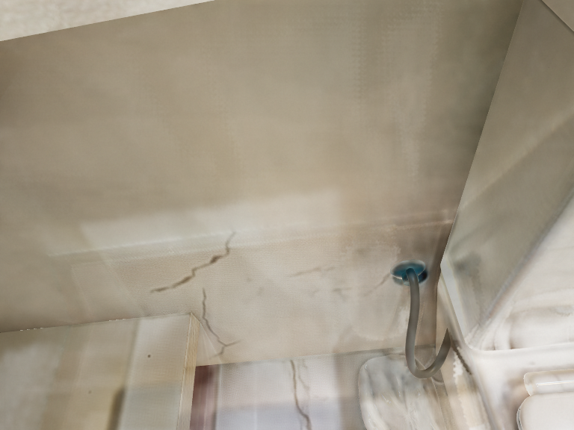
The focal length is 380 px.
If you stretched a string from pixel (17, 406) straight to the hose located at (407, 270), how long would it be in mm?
roughly 659 millimetres
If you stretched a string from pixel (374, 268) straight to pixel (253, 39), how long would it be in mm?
roughly 392 millimetres
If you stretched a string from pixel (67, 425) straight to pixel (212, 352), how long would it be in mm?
roughly 315 millimetres
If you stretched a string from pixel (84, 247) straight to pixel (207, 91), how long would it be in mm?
roughly 303 millimetres
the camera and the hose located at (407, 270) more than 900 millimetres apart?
nope
